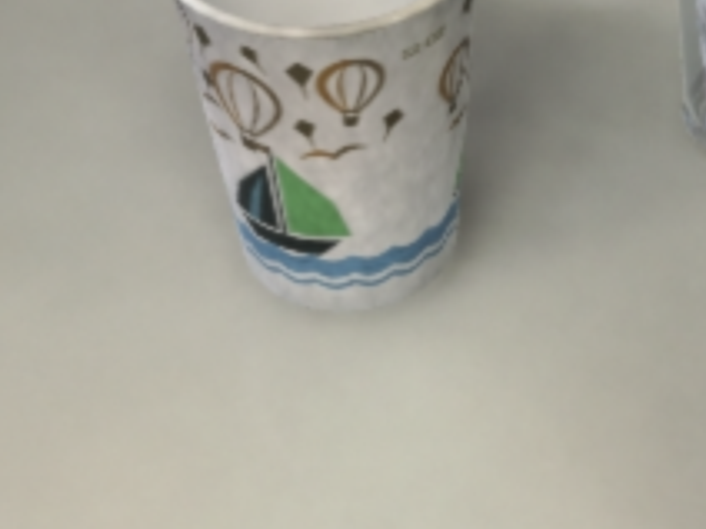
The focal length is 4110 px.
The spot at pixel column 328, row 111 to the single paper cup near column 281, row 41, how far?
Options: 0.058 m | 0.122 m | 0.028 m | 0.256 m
0.028 m
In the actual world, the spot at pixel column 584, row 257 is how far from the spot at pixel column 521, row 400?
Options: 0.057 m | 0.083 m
0.057 m
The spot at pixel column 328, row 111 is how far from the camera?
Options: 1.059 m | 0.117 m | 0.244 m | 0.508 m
1.059 m
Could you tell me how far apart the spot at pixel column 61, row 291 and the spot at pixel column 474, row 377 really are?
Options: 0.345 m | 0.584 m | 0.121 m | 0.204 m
0.121 m
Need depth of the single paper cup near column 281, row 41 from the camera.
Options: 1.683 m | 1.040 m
1.040 m
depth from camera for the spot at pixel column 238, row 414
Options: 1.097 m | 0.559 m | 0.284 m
1.097 m
